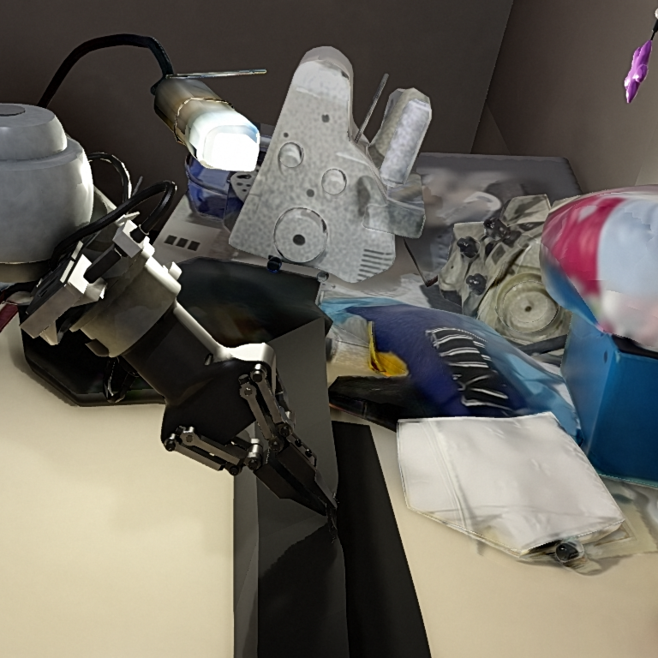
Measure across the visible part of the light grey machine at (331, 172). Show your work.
Physical size ≈ 22.6 cm
Opposite edges: (272, 135), (422, 230)
Size in the image = √((422 − 272)² + (230 − 135)²) = 178 px
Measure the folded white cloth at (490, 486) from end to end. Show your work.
Physical size ≈ 18.7 cm
Opposite edges: (403, 490), (602, 481)
Size in the image = √((602 − 403)² + (490 − 481)²) = 199 px
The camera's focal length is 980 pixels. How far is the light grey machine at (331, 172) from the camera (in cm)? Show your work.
Distance = focal length × physical size ÷ size in the image = 980 × 22.6 ÷ 178 = 124.4 cm
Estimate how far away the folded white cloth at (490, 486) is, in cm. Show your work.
Distance = focal length × physical size ÷ size in the image = 980 × 18.7 ÷ 199 = 92.1 cm
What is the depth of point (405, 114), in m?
1.197
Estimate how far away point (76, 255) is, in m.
0.560
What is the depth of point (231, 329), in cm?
104.5
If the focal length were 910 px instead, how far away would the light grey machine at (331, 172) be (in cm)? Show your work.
Distance = focal length × physical size ÷ size in the image = 910 × 22.6 ÷ 178 = 115.5 cm
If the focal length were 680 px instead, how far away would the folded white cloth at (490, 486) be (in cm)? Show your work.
Distance = focal length × physical size ÷ size in the image = 680 × 18.7 ÷ 199 = 63.9 cm
